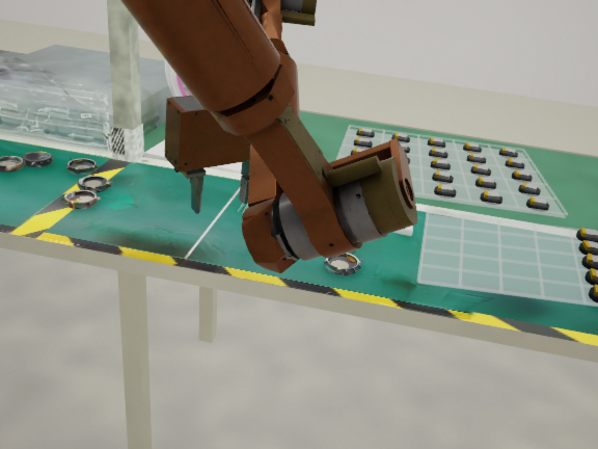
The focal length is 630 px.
Does the clear tray at column 518, row 261 lie beyond 60 cm of the camera? Reply YES or NO.
=> YES
Range to the silver watch case at column 76, row 201? Answer in a sentence.
=> Looking through the camera, the silver watch case at column 76, row 201 is about 98.4 cm away.
What depth would a depth sensor at the camera report for point column 209, row 138? Answer in a sentence.
=> Measured from the camera, point column 209, row 138 is 80.8 cm away.
